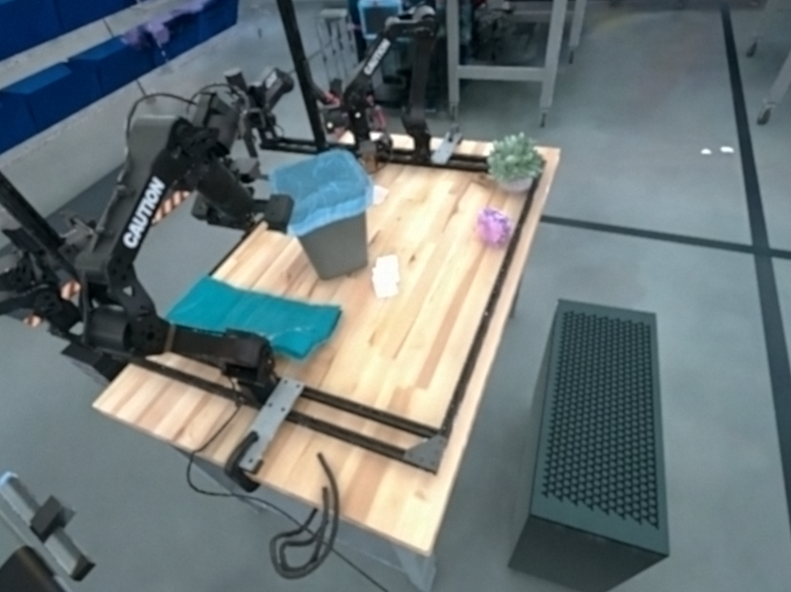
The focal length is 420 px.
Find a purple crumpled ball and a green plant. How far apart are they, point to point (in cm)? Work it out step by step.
Purple crumpled ball: pixel (496, 224), depth ≈ 102.0 cm
Green plant: pixel (510, 166), depth ≈ 113.0 cm
Difference across the image ≈ 19.2 cm
Depth difference = 113.0 − 102.0 = 11.0 cm
Straight-line distance = √(difference across the image² + depth difference²) = √(19.2² + 11.0²) = 22.1 cm
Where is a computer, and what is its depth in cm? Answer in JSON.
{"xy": [573, 522], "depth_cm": 81.7}
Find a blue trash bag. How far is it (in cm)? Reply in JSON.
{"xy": [325, 194], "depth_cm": 86.7}
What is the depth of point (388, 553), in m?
1.11
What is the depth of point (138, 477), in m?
1.59
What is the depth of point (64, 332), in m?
1.02
